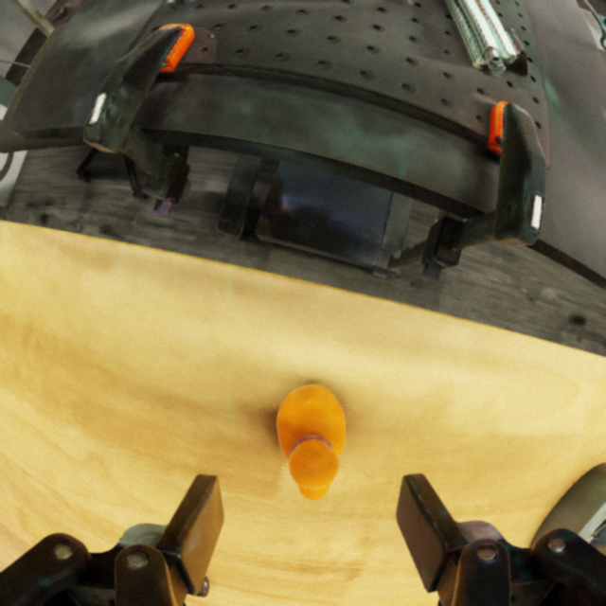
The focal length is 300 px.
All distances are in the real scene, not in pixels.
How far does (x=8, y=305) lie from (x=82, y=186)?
1.04m

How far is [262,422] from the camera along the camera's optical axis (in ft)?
0.55

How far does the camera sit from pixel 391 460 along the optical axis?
0.549ft

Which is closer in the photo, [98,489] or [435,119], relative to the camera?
[435,119]

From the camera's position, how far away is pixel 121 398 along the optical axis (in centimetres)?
16.5

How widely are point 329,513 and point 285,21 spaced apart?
328 millimetres

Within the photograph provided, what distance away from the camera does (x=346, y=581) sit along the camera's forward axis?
171 millimetres

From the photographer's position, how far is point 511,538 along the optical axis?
0.17m

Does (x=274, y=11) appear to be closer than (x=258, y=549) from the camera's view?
Yes

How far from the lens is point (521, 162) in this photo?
4.48 inches

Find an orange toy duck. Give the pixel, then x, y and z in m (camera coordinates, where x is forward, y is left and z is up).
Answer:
(305, 426), at (0.141, -0.001, -0.061)

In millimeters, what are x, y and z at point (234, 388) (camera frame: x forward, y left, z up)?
(165, 39, -49)

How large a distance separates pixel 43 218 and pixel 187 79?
1.25 meters

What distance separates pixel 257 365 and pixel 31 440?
0.23 m

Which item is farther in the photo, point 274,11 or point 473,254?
point 473,254

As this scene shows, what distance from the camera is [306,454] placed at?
11.8 centimetres

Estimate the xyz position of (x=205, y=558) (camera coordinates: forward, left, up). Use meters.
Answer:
(0.062, 0.028, -0.073)

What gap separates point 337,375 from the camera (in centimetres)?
16.5
